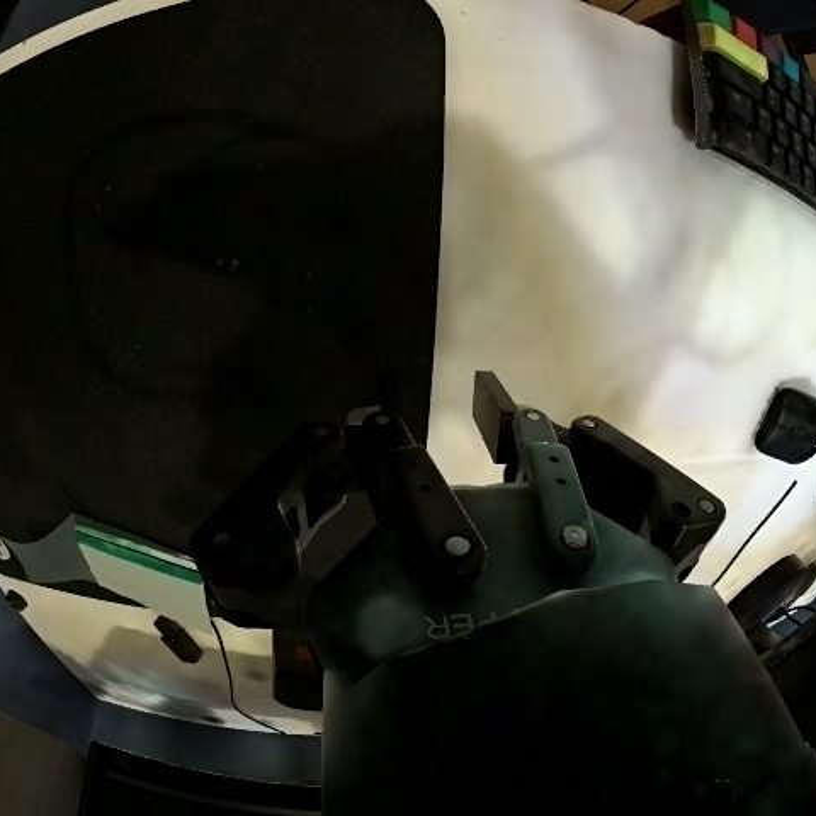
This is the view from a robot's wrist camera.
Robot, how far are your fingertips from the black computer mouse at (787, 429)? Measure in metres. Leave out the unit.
0.307
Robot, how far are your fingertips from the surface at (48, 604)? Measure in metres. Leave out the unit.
0.449
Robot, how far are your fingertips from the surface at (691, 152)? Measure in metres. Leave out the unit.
0.201
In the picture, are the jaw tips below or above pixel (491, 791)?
above
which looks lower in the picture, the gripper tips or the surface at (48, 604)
the surface at (48, 604)
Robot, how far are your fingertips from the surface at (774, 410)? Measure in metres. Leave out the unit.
0.294
